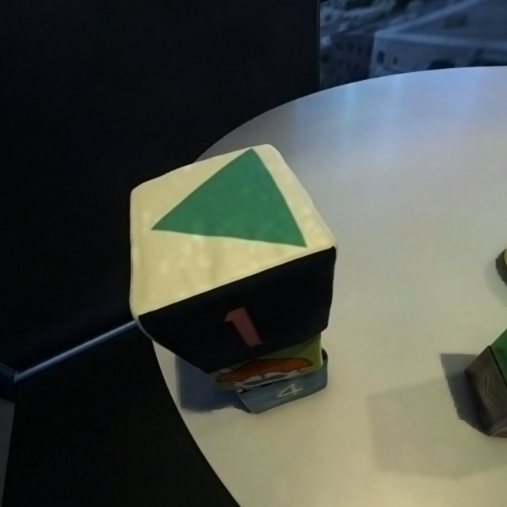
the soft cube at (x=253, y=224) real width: 3 inches
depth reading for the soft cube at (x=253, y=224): 4 inches
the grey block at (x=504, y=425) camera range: 8 inches
